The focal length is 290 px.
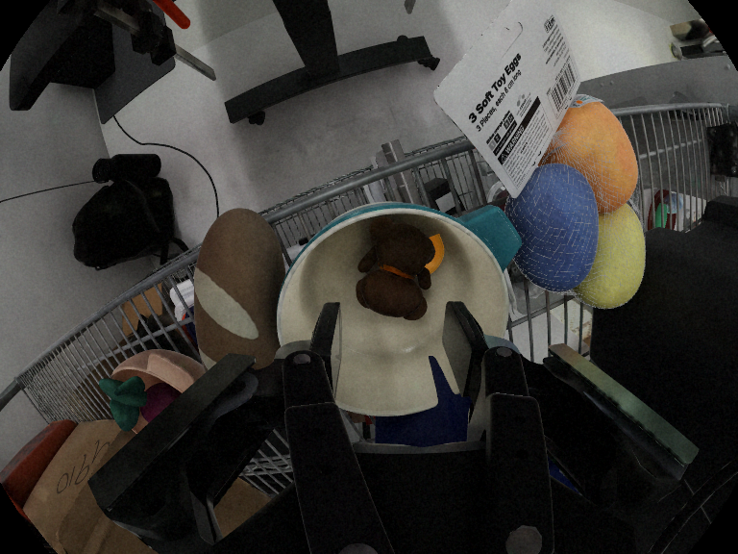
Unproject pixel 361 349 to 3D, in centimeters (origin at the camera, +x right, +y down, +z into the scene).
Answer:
(-0.5, 5.5, 21.5)

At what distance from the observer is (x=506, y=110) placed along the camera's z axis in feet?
0.34

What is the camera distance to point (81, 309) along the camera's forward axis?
539mm

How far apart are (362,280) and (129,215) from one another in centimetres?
85.1

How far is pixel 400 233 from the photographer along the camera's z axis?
16.0 centimetres

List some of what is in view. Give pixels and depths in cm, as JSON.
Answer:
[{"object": "small brown plush bear", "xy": [407, 244], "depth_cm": 15.9}]

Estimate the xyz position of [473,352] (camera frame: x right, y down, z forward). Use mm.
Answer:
(33, 24, 86)

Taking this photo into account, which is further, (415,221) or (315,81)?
(315,81)

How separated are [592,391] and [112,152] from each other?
4.518 ft

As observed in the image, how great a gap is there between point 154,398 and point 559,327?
1406 mm

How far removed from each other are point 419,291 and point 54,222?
1026 mm

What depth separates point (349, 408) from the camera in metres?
0.16

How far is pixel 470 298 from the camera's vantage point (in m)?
0.19

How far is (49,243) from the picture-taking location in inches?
18.11

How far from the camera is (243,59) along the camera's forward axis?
0.70 metres

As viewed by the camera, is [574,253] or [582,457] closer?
[582,457]

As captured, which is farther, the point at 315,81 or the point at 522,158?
the point at 315,81

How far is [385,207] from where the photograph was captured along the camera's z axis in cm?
12.7
